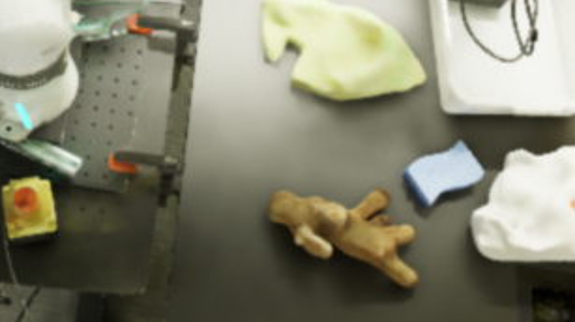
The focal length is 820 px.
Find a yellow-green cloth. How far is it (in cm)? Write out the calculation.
Pixel: (319, 27)
Endpoints: (262, 29), (424, 76)
Span in the image = sqrt((424 - 262)^2 + (76 - 29)^2) = 169 px
Real span: about 27.9 cm
Distance = focal length * real span / span in the image = 820 * 27.9 / 169 = 135.4 cm
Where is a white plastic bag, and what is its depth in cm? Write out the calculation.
Pixel: (530, 197)
Endpoints: (557, 260), (574, 146)
Span in the image = sqrt((574 - 557)^2 + (260 - 146)^2) = 115 px
Real span: about 18.2 cm
Distance = focal length * real span / span in the image = 820 * 18.2 / 115 = 129.8 cm
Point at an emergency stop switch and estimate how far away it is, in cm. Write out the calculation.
Pixel: (27, 223)
Endpoints: (24, 179), (34, 241)
Span in the image = sqrt((34 - 24)^2 + (241 - 179)^2) = 63 px
Real span: about 8.9 cm
Distance = focal length * real span / span in the image = 820 * 8.9 / 63 = 115.8 cm
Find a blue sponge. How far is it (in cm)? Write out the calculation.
Pixel: (456, 163)
Endpoints: (411, 189), (473, 157)
Span in the image = sqrt((473 - 411)^2 + (189 - 157)^2) = 70 px
Real span: about 11.4 cm
Distance = focal length * real span / span in the image = 820 * 11.4 / 70 = 133.5 cm
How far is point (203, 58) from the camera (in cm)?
133.5
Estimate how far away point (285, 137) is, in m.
1.303
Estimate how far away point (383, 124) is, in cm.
132.7
